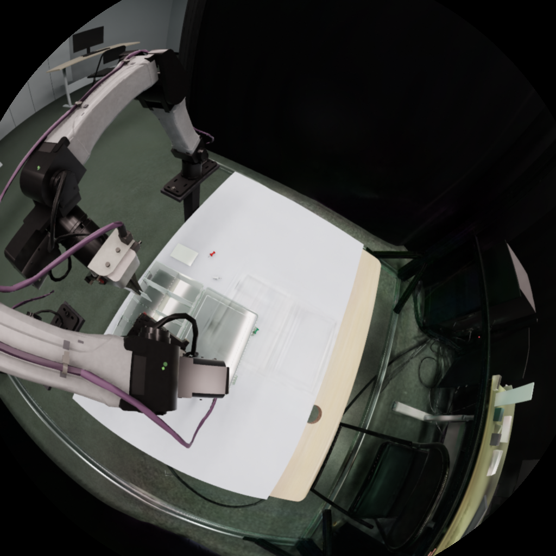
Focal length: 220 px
<question>If I'm looking through this camera, how far away is the surface at column 90, row 422 in m? Answer in a sentence.</question>
<answer>The distance between the lens and the surface at column 90, row 422 is 0.633 m.</answer>
<question>If I'm looking through this camera, how far away is the divider seen at column 185, row 254 in m? Answer in a sentence.</question>
<answer>The distance between the lens and the divider seen at column 185, row 254 is 0.502 m.</answer>
<question>If I'm looking through this camera, how far away is the surface at column 383, row 317 in m? Answer in a sentence.</question>
<answer>The distance between the lens and the surface at column 383, row 317 is 1.406 m.</answer>
<question>If I'm looking through this camera, how far away is the surface at column 50, row 299 in m? Answer in a sentence.</question>
<answer>The distance between the lens and the surface at column 50, row 299 is 0.780 m.</answer>
<question>If I'm looking through this camera, how far away is the folding chair seen at column 392, row 493 in m? Answer in a sentence.</question>
<answer>The distance between the lens and the folding chair seen at column 392, row 493 is 0.526 m.</answer>
